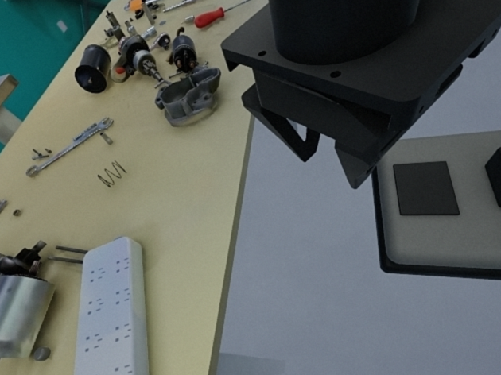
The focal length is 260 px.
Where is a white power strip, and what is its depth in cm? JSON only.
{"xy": [114, 349], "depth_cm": 26.9}
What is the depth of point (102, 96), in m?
0.619
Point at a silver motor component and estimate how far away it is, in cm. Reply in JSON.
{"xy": [16, 320], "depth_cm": 30.5}
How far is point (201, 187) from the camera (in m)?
0.379
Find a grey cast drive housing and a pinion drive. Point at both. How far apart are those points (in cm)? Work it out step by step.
Grey cast drive housing: pixel (192, 98), depth ≈ 44.3 cm
Pinion drive: pixel (138, 48), depth ≈ 57.6 cm
Difference in the image plane ≈ 22.5 cm
Depth difference = 57.6 − 44.3 = 13.3 cm
Straight-line distance = √(difference in the image plane² + depth difference²) = √(22.5² + 13.3²) = 26.1 cm
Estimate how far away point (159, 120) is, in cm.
49.7
